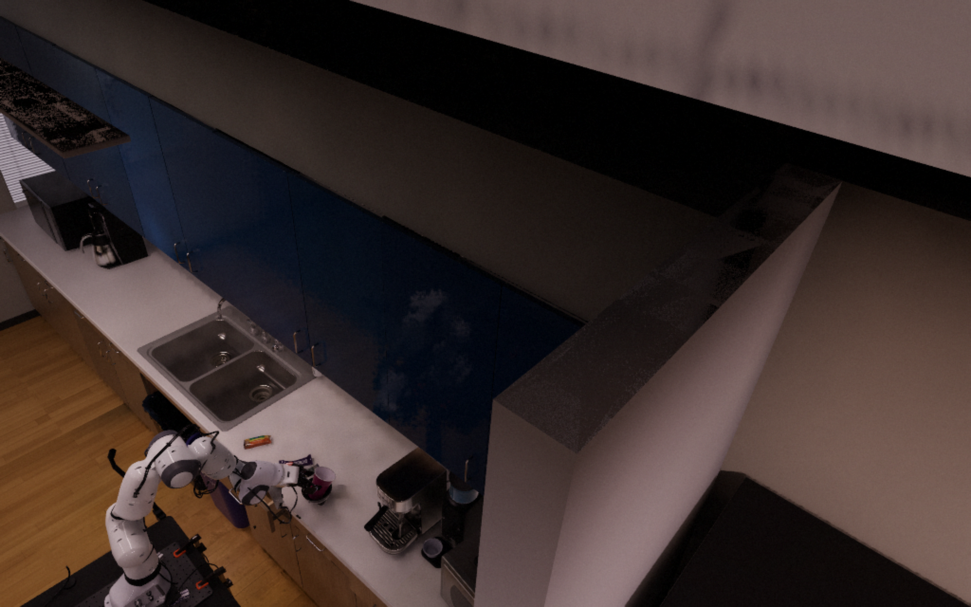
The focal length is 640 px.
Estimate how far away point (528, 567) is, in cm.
86.5
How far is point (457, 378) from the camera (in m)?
1.882
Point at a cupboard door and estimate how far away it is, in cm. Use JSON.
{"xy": [421, 276], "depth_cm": 178.6}
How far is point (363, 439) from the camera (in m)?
2.967
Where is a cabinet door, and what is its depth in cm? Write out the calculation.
Location: (200, 186)
Opposite edges: (182, 111), (227, 301)
Apparent span = √((227 − 182)² + (301 − 111)²) = 195 px
Actual span ≈ 83.2 cm
Depth = focal length × actual span ÷ apparent span = 640 × 83.2 ÷ 195 = 273.1 cm
